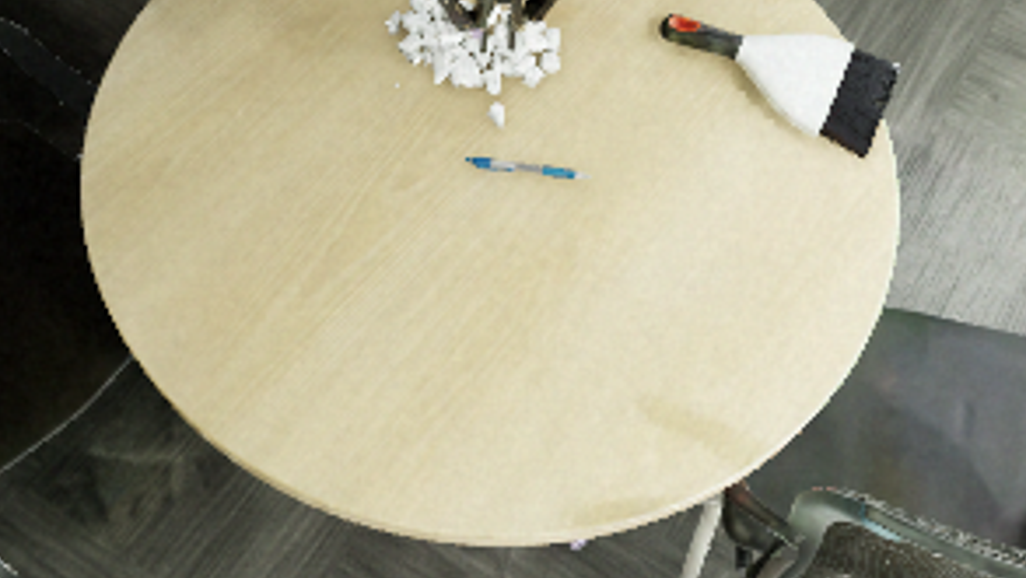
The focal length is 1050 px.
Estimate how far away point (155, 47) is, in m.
1.22
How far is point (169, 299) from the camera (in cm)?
107.7
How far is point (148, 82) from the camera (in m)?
1.20
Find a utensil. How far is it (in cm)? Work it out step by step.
Location: (828, 96)
Opposite edges: (662, 18), (882, 112)
Span in the image = √((882 - 662)² + (112 - 18)²) = 239 px
Real span ≈ 28.5 cm
Distance = focal length × real span / span in the image = 1050 × 28.5 / 239 = 125.2 cm
